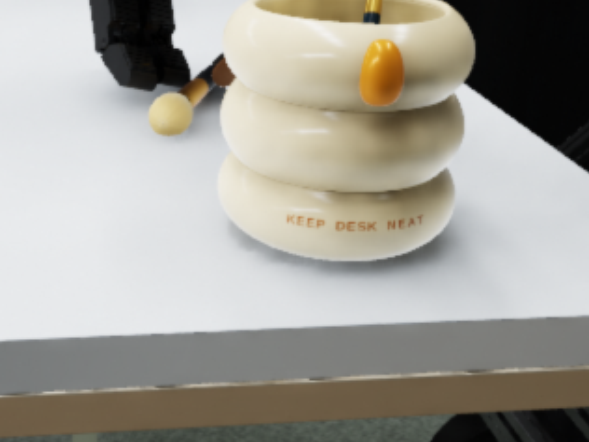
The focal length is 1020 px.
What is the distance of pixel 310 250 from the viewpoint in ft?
1.379

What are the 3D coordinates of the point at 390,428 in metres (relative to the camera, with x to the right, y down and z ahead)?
(0.131, 0.286, 1.450)

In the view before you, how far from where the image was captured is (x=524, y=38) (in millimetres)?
2200

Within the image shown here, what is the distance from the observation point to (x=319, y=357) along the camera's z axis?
0.384 meters

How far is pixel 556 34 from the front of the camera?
2.232 meters

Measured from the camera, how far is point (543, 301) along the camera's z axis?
41.1 cm

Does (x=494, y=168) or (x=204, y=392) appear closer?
(x=204, y=392)

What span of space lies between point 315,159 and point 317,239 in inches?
1.35

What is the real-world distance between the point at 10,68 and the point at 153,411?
388 mm

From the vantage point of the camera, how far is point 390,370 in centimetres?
39.3

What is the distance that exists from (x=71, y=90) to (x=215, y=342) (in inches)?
12.76

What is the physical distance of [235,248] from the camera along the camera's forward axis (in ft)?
1.432

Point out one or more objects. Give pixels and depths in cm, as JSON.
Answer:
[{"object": "cream ribbed container", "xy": [356, 105], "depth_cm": 39.6}]

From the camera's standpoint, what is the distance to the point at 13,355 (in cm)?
35.6

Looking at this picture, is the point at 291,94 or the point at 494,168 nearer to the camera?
the point at 291,94

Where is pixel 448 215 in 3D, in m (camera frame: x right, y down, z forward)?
(0.064, -0.003, 0.440)
